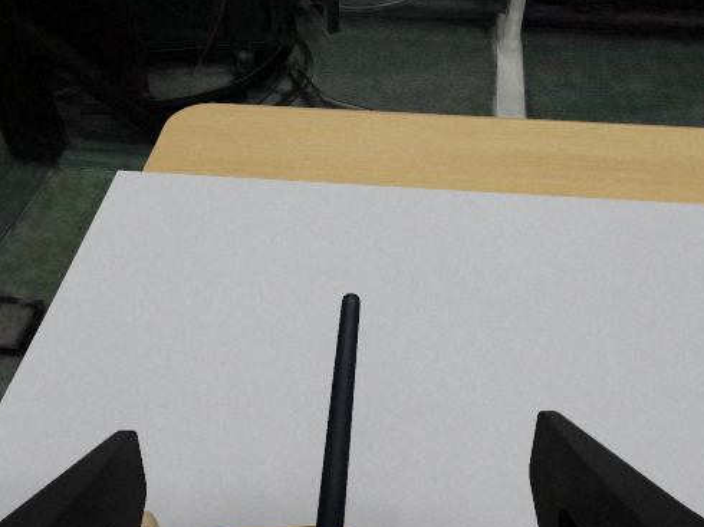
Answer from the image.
(1) depth of the black brush at (339, 461)
Answer in centimetres.
Solution: ~14.7 cm.
(2) What's the z-distance of pixel (305, 395) from the camera (centimetres)?
Solution: ~26.5 cm.
(3) Guess how far pixel (401, 381) is from the lens. Answer in centimetres.
Solution: ~27.0 cm.
(4) Please determine whether pixel (673, 318) is closer to the camera than pixel (158, 164).
Solution: Yes.
(5) In this image, which is closer: pixel (364, 279) or pixel (142, 437)?
Solution: Pixel (142, 437).
